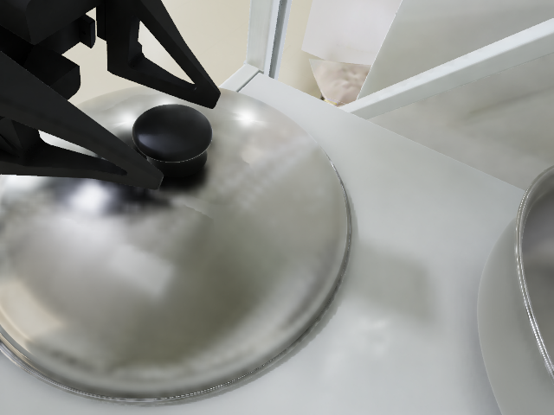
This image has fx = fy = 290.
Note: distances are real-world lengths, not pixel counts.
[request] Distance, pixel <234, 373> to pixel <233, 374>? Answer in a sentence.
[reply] A string stretched from pixel <234, 373> to pixel <233, 374> would measure 0.1 cm.
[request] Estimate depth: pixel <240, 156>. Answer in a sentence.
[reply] From the viewpoint of this photo, pixel <240, 156> is 18.3 cm away.
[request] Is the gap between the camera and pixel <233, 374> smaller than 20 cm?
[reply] yep
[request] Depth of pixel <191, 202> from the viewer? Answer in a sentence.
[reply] From the viewpoint of this photo, pixel <191, 202> is 15.8 cm away.
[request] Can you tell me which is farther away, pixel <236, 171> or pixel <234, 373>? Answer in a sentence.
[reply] Between pixel <236, 171> and pixel <234, 373>, the object deeper in the scene is pixel <236, 171>.
